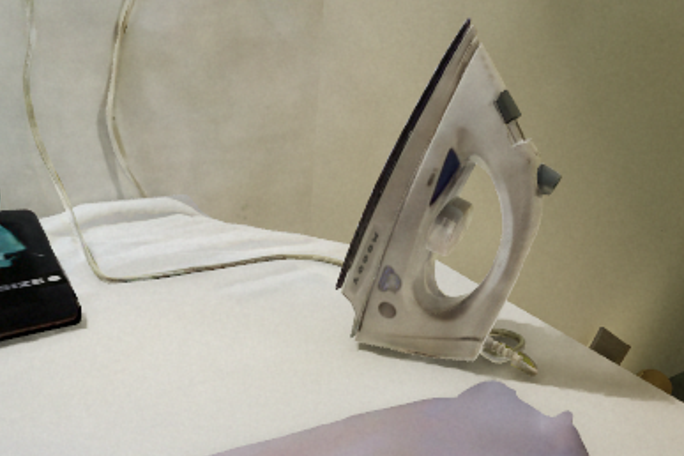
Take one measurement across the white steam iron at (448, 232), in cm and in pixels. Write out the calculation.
Real span ≈ 23.6 cm
Edges: (422, 355), (487, 51)
Span in the image = √((487 - 422)² + (355 - 51)²) = 311 px
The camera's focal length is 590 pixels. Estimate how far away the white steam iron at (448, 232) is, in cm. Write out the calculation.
Distance from the camera = focal length · real span / span in the image = 590 · 23.6 / 311 = 44.8 cm
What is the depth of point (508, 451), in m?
0.397
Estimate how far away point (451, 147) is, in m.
0.420
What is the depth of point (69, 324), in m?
0.510
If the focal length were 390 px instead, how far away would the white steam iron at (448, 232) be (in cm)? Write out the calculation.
Distance from the camera = focal length · real span / span in the image = 390 · 23.6 / 311 = 29.6 cm
